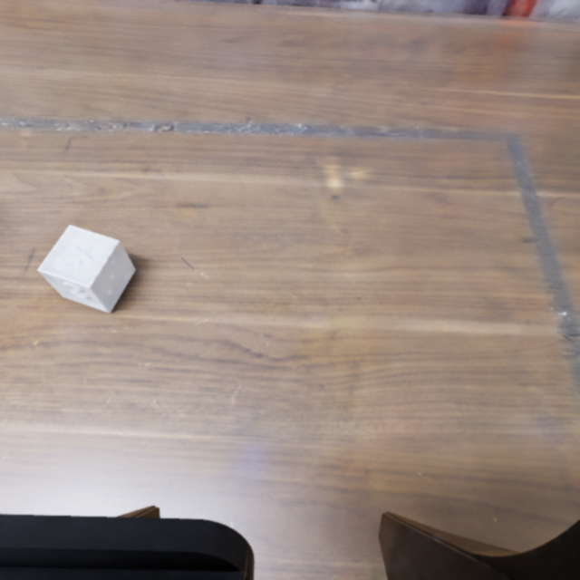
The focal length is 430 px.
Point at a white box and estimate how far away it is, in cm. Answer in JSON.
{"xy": [102, 265], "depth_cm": 38.1}
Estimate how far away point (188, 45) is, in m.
0.61
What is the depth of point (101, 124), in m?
0.53
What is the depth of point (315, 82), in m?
0.58
